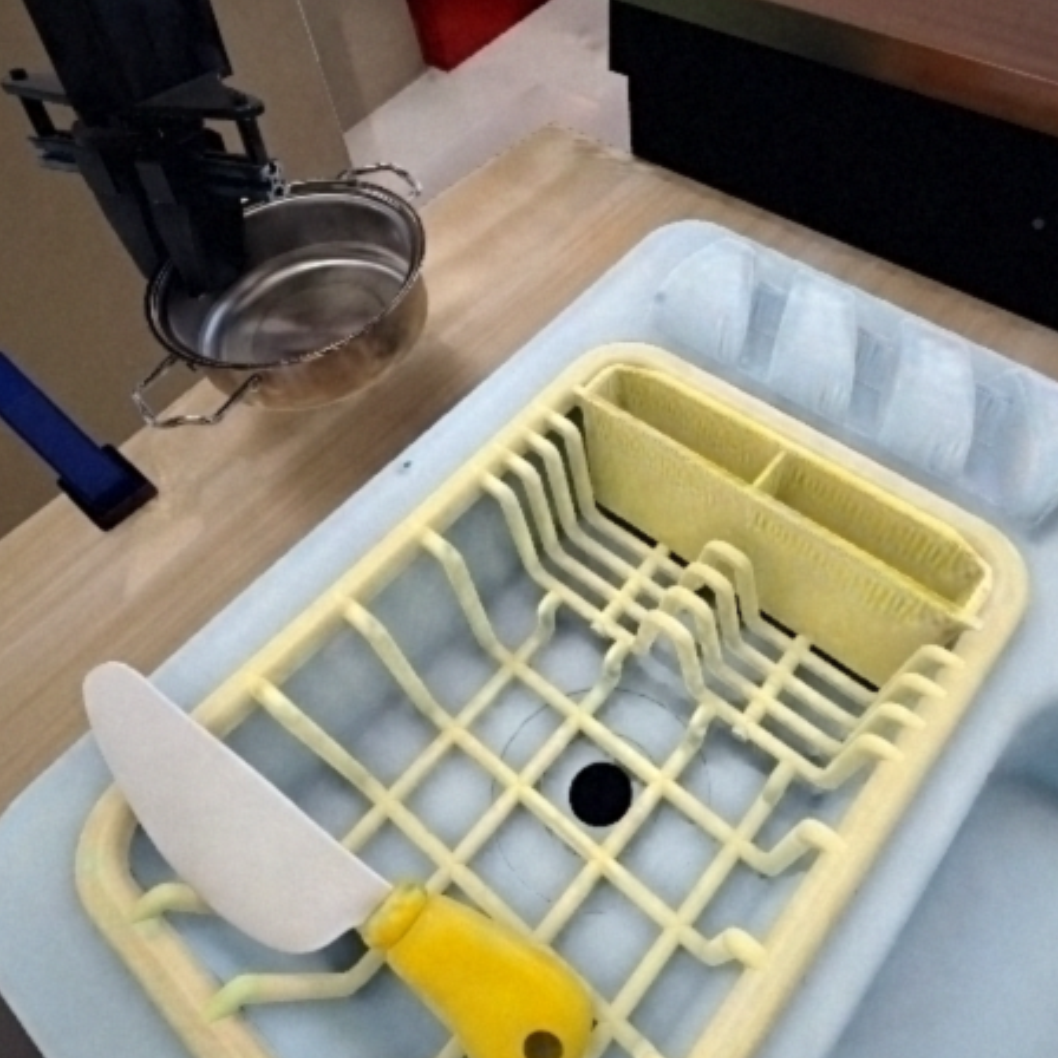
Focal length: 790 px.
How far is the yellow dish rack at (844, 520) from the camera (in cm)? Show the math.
Real span ≈ 15.2 cm
Edges: (470, 896), (918, 485)
Span in the image = √((918 - 470)² + (896 - 485)²) = 608 px
Depth = focal length · real span / span in the image = 790 · 15.2 / 608 = 19.8 cm
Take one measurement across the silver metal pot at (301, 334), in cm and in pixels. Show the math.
Real span ≈ 9.7 cm
Edges: (144, 318), (420, 273)
Span in the image = √((420 - 144)² + (318 - 273)²) = 280 px
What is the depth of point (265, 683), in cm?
17.9
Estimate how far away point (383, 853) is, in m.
0.213
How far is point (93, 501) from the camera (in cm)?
30.8
